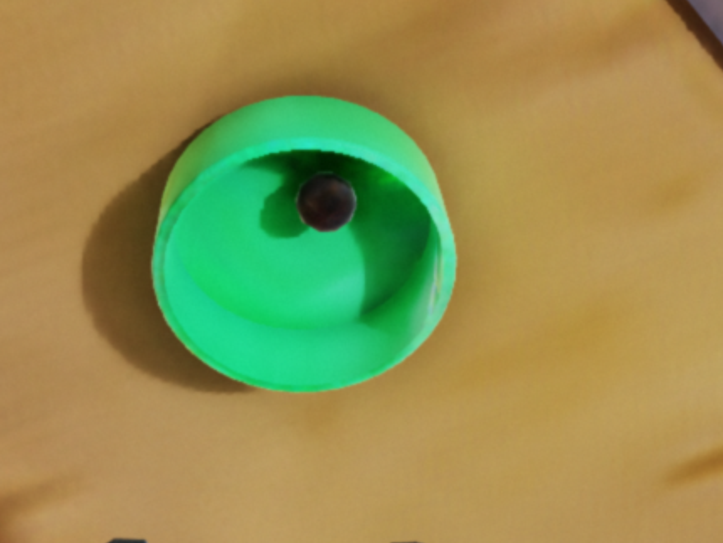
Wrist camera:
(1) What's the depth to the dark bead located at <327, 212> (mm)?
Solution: 141mm
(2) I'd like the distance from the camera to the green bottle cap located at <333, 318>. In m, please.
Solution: 0.156m
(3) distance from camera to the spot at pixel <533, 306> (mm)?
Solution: 159mm
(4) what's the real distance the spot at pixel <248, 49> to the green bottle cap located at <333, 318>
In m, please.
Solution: 0.032m
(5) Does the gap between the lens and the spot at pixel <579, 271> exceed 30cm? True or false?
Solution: False
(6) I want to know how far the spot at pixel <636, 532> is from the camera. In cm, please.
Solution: 17.9cm
